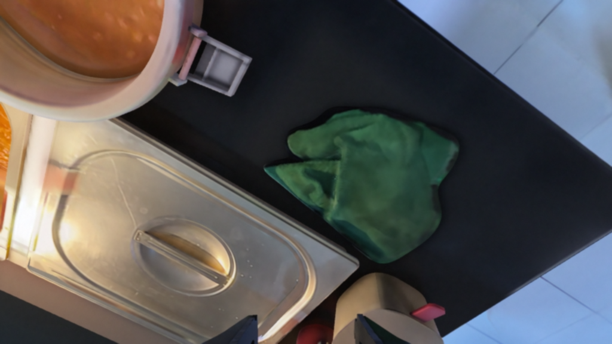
What's the distance from my viewpoint to the green cloth near x=348, y=158?
29.4 centimeters.

depth from camera for the beige lidded container near x=397, y=290
33.7 centimeters.

What distance separates the covered tray near x=272, y=316 from the camera?
39.1 centimeters.

Tell me which of the pink handle near x=427, y=314 and the surface at x=132, y=263 sits nearer to the lens.
The pink handle near x=427, y=314.

What's farther from the viewpoint: the surface at x=403, y=128 or the steel tray lid near x=105, y=198?
The steel tray lid near x=105, y=198.

What depth would a depth sensor at the camera report for the surface at x=455, y=200?
30.9 centimeters.

am i right that the surface at x=235, y=272 is further from camera than the surface at x=209, y=137
(yes/no)
Yes.

